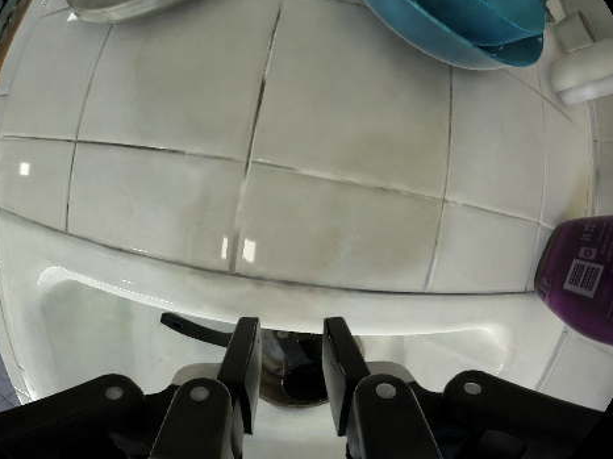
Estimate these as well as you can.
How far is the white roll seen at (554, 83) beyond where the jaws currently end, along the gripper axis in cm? 4.8 cm.
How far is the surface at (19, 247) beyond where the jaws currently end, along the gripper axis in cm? 3.1 cm.
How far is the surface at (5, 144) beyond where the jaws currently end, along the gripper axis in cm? 3.2 cm.
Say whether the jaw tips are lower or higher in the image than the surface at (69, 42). Lower.
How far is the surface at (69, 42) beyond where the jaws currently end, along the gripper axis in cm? 3.4 cm.
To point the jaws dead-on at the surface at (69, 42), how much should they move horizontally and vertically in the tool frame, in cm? Left 15.9 cm; up 16.6 cm.
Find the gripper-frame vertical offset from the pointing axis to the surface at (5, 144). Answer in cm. Up 9.7 cm.
